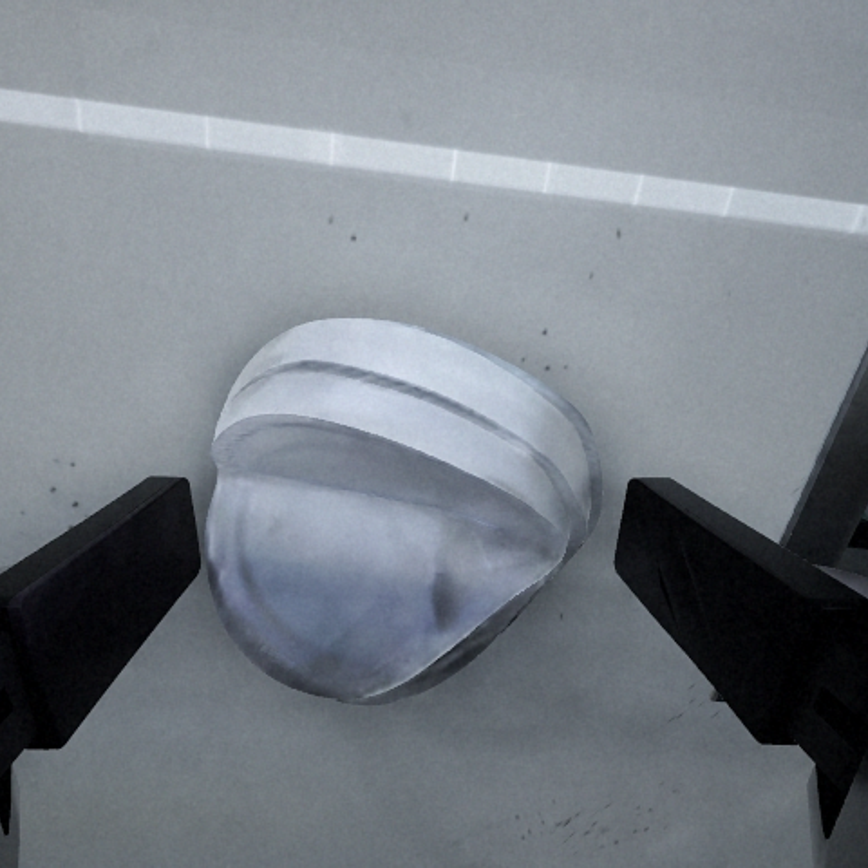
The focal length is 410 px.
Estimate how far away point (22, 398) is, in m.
0.098
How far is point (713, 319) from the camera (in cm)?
9.4
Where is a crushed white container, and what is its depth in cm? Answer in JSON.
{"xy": [411, 592], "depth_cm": 9.3}
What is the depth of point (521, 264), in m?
0.090
